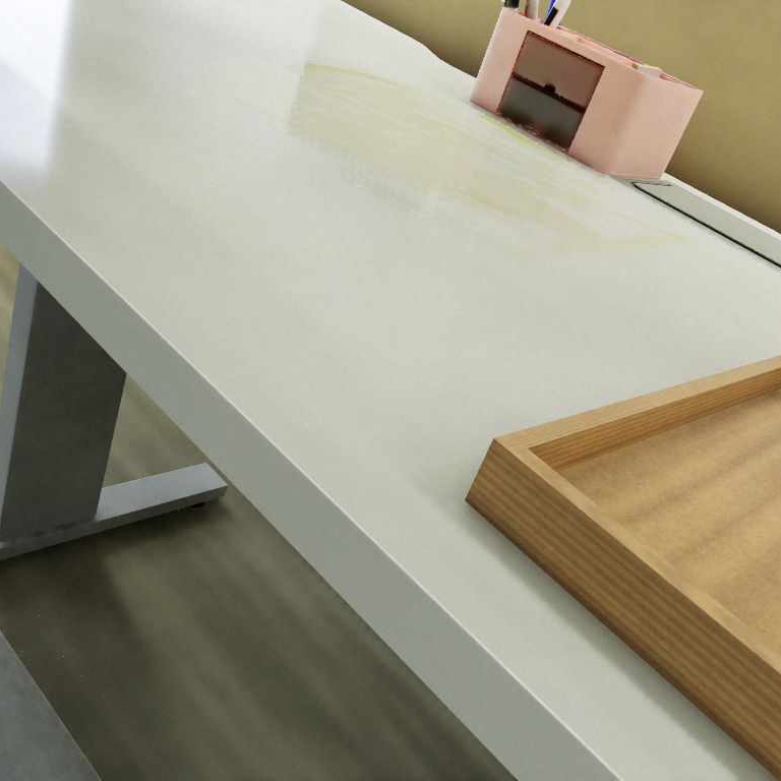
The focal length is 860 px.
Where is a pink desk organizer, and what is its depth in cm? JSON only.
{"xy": [619, 100], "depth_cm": 82.3}
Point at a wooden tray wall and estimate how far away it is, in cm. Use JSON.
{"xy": [708, 392], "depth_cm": 36.9}
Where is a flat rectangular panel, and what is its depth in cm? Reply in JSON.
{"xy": [619, 180], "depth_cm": 84.7}
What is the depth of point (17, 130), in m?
0.401
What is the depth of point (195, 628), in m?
1.265
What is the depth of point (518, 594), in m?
0.244
